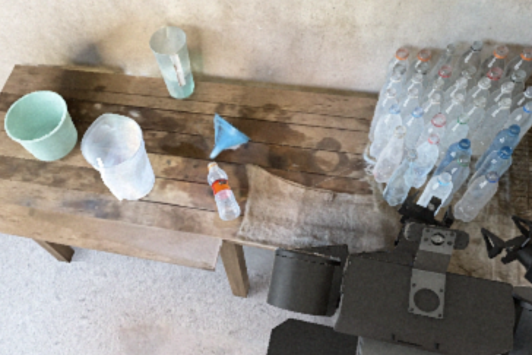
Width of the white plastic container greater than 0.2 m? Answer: No
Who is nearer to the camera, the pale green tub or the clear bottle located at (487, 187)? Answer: clear bottle
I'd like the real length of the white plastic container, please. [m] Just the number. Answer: 0.28
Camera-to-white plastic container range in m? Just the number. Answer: 1.44
